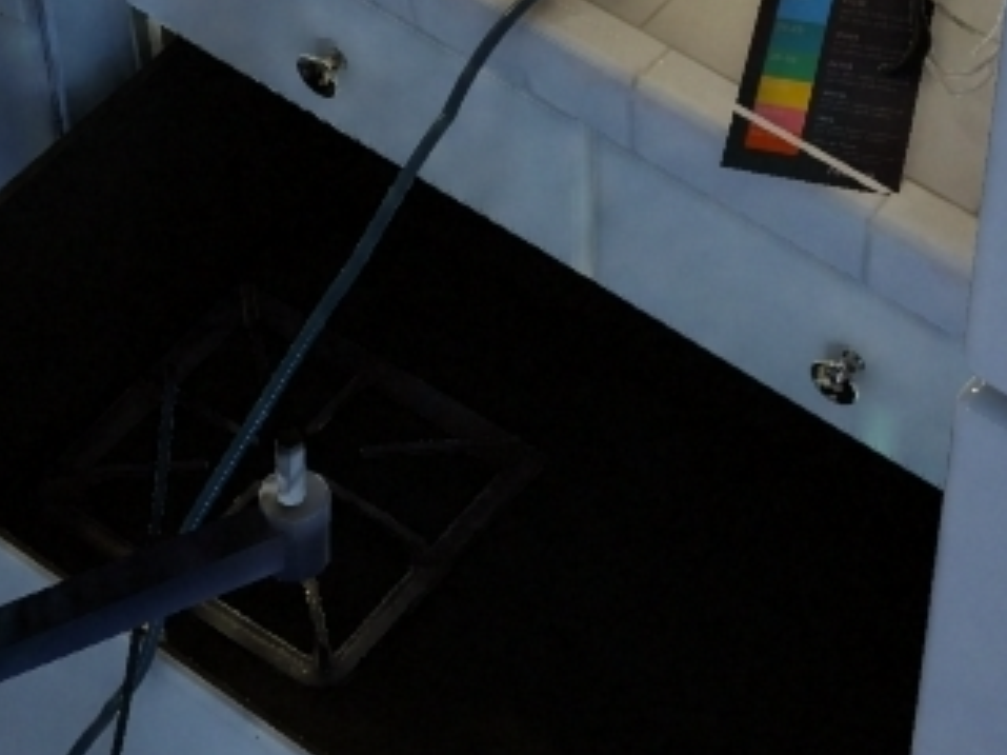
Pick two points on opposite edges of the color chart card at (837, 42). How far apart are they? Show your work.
Actual size ≈ 8.4 cm
Edges: (754, 27), (902, 55)
Apparent size = √((902 − 754)² + (55 − 27)²) = 151 px
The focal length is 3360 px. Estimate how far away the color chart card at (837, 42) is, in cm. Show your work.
Distance from the camera = focal length × actual size / apparent size = 3360 × 8.4 / 151 = 186.9 cm
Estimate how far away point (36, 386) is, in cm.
223.5
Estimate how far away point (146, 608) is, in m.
1.310
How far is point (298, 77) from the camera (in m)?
2.082
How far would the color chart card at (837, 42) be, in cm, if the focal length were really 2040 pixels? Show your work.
Distance from the camera = focal length × actual size / apparent size = 2040 × 8.4 / 151 = 113.5 cm
